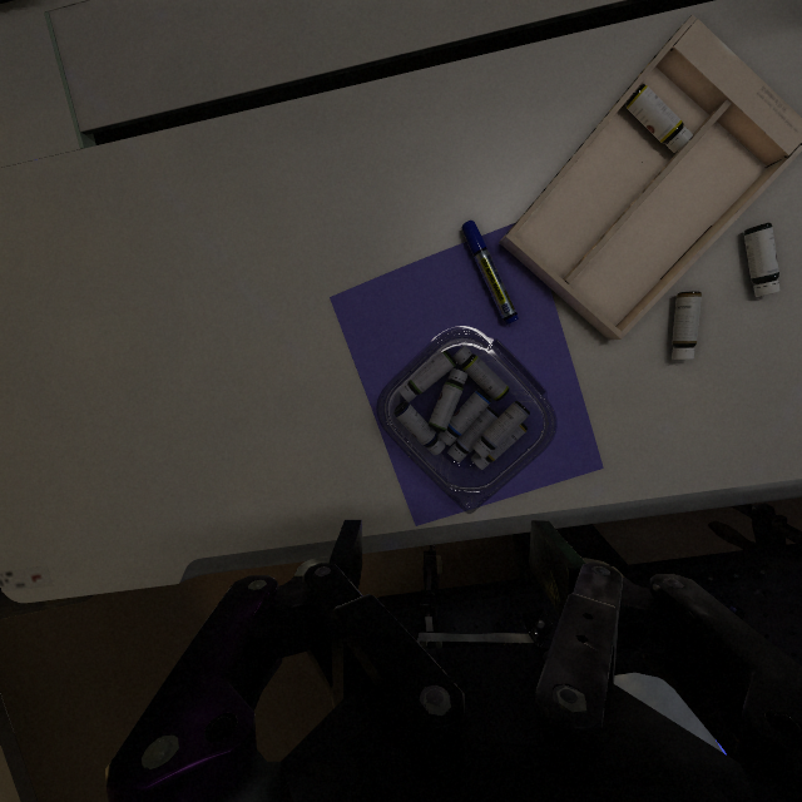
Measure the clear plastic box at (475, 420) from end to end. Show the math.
Actual size ≈ 18.0 cm
Endpoints: (414, 357), (523, 469)
Apparent size = √((523 − 414)² + (469 − 357)²) = 156 px
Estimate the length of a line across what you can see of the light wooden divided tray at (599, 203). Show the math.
Actual size ≈ 18.5 cm
Endpoints: (595, 127), (719, 237)
Apparent size = √((719 − 595)² + (237 − 127)²) = 166 px
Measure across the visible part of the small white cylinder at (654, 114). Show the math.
Actual size ≈ 6.3 cm
Endpoints: (634, 94), (675, 135)
Apparent size = √((675 − 634)² + (135 − 94)²) = 58 px
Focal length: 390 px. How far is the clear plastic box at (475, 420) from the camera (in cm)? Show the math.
Depth = focal length × actual size ÷ apparent size = 390 × 18.0 ÷ 156 = 45.0 cm
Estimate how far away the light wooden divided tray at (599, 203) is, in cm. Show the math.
Depth = focal length × actual size ÷ apparent size = 390 × 18.5 ÷ 166 = 43.5 cm
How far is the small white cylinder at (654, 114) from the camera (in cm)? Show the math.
Depth = focal length × actual size ÷ apparent size = 390 × 6.3 ÷ 58 = 42.4 cm
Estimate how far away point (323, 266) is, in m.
0.497
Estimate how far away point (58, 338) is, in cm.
53.4
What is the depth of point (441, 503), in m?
0.532
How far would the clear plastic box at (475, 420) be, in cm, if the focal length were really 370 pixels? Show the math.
Depth = focal length × actual size ÷ apparent size = 370 × 18.0 ÷ 156 = 42.7 cm
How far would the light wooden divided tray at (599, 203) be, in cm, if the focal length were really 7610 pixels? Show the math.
Depth = focal length × actual size ÷ apparent size = 7610 × 18.5 ÷ 166 = 848.1 cm
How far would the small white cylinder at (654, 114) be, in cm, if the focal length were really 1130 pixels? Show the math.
Depth = focal length × actual size ÷ apparent size = 1130 × 6.3 ÷ 58 = 122.7 cm
